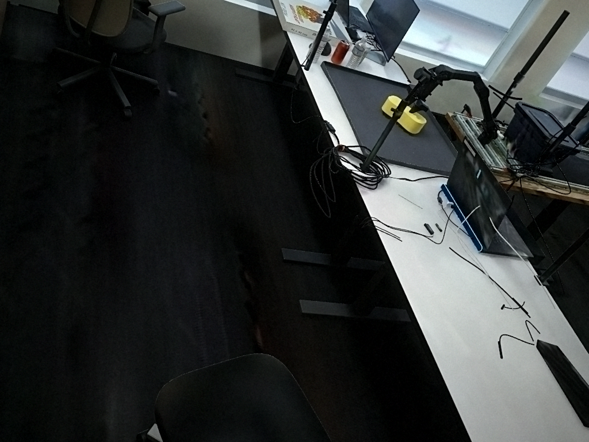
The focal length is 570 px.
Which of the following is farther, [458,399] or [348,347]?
[348,347]

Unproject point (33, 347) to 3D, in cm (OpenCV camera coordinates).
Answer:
(-95.0, 46.2, 207.6)

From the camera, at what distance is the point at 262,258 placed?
2.892 meters

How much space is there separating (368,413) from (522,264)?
0.909 m

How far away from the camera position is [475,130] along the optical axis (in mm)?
3177

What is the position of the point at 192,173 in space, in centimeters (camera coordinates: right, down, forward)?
(-56.6, -26.3, 316.2)

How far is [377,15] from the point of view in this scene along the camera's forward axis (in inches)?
135.49

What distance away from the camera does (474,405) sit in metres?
1.681

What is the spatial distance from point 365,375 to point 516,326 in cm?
80.6

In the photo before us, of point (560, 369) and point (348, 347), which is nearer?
point (560, 369)

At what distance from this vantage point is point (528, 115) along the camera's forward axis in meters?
3.058

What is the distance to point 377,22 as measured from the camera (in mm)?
3413

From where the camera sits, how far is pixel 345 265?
3.067 meters

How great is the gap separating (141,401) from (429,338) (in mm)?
1070

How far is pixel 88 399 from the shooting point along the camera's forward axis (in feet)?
6.626

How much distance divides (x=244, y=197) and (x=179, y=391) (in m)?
1.656

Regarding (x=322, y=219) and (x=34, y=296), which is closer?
(x=34, y=296)

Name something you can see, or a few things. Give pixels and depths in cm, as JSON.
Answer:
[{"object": "monitor", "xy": [390, 30], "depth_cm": 323.0}, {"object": "red soda can", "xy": [342, 44], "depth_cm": 306.2}, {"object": "black laptop", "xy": [470, 168], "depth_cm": 235.2}, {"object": "office chair", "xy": [125, 25], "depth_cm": 287.1}]
